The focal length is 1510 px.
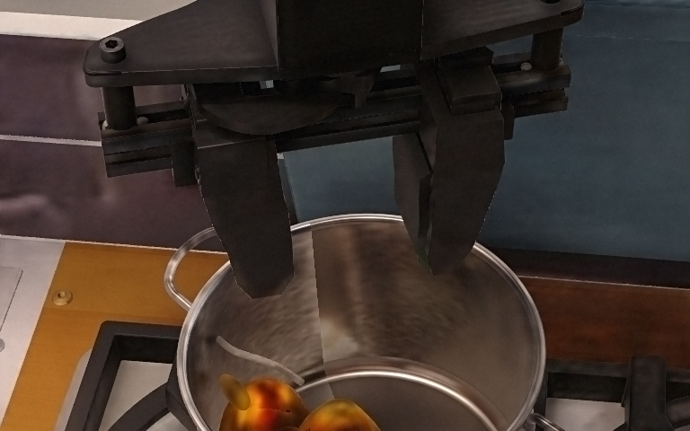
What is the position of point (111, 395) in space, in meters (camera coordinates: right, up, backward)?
(-0.074, -0.057, -0.481)

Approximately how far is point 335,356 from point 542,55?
0.528ft

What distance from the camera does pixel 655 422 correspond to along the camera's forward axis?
1.451 ft

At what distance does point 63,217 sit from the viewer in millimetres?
536

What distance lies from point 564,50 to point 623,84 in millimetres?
21

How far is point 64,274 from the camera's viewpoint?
0.534 meters

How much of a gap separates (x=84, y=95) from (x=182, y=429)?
113 millimetres

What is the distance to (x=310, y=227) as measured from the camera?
41.3 cm

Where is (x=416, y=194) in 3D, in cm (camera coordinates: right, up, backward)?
(1.6, 0.5, -32.9)

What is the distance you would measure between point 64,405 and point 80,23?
122mm

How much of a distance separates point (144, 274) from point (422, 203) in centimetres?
22.4

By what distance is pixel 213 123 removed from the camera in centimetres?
30.2

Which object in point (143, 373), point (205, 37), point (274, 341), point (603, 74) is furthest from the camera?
point (143, 373)

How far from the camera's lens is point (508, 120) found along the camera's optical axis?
0.323 metres

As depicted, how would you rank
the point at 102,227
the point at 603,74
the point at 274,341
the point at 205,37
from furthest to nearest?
the point at 102,227 → the point at 274,341 → the point at 603,74 → the point at 205,37

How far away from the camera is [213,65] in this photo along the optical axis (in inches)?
11.72

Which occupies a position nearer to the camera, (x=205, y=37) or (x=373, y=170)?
(x=205, y=37)

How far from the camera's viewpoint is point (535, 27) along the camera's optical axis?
0.309 metres

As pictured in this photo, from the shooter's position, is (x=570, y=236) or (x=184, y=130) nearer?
(x=184, y=130)

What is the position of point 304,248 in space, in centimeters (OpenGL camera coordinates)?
(-1.1, -0.9, -41.8)

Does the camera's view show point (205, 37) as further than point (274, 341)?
No

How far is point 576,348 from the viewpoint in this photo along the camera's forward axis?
0.504 metres

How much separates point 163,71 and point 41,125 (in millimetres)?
218
